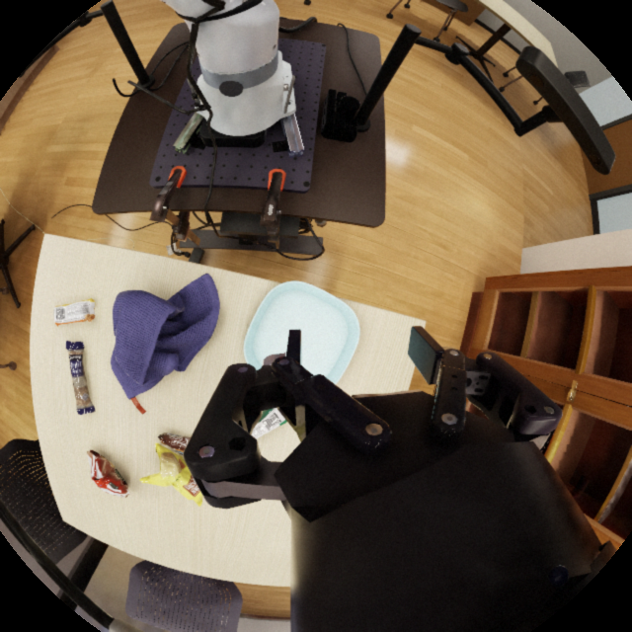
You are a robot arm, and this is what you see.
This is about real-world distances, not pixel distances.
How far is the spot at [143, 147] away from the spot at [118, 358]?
16.3 inches
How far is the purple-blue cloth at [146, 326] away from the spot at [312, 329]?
11.2 inches
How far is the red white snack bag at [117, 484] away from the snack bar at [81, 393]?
8.4 inches
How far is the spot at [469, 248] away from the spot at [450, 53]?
51.7 inches
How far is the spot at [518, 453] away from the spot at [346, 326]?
17.6 inches
